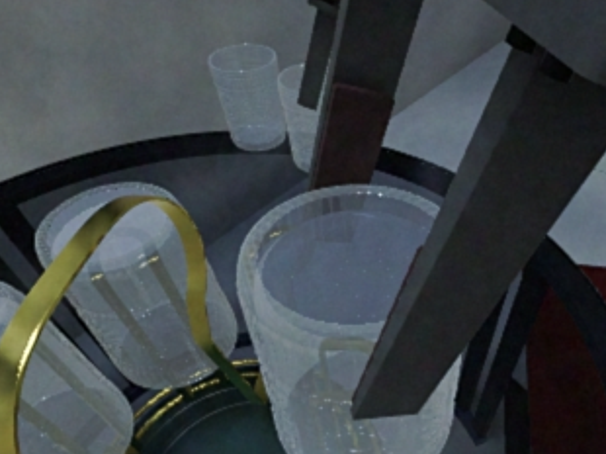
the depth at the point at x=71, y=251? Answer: 6.3 in.
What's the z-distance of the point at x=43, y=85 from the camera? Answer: 34.8 in.
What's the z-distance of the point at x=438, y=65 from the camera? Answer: 69.0 in.
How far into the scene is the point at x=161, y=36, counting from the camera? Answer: 39.5 in.
